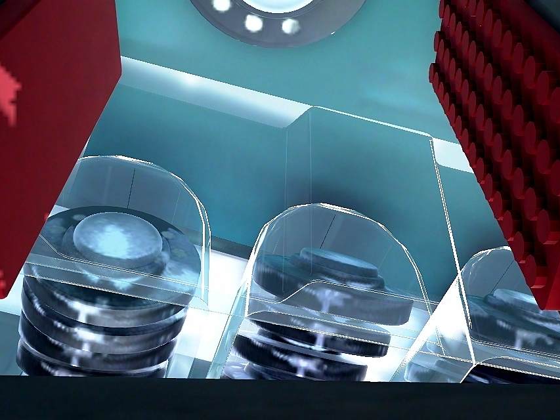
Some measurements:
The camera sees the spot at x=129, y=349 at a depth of 5.5 in.
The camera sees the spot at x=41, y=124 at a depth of 2.8 in.
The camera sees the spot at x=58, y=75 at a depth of 3.0 in.
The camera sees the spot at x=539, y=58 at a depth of 2.6 in.
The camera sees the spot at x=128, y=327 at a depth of 5.5 in.
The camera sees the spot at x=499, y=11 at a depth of 3.1 in.
